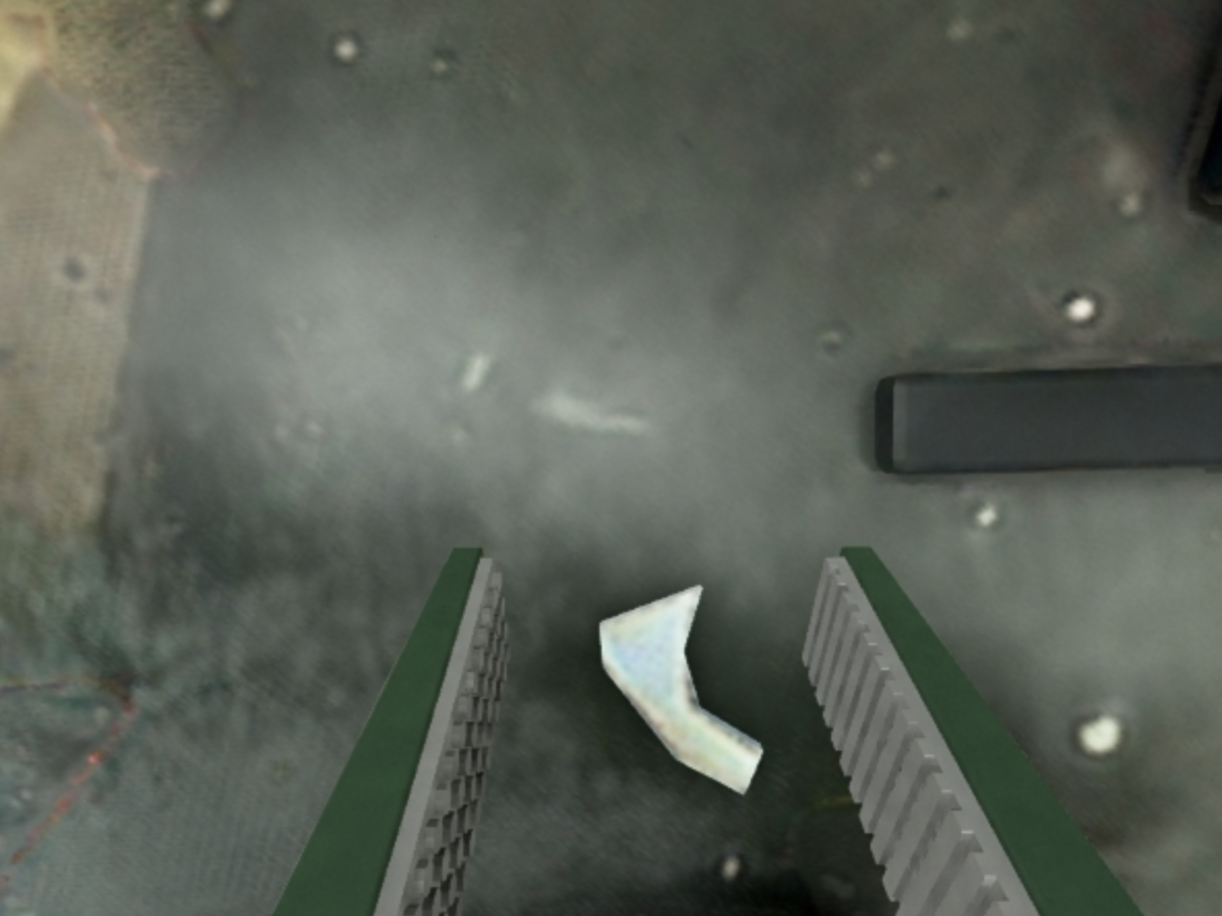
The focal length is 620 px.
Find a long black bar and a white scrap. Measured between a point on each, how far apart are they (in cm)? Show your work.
Long black bar: pixel (962, 437), depth ≈ 12.9 cm
White scrap: pixel (660, 660), depth ≈ 14.4 cm
Gap in the image plane ≈ 8.0 cm
Depth gap = 14.4 − 12.9 = 1.5 cm
Total distance = √(gap in the image plane² + depth gap²) = √(8.0² + 1.5²) = 8.1 cm
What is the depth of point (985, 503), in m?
0.14
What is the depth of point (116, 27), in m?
0.14
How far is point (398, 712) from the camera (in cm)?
7.0
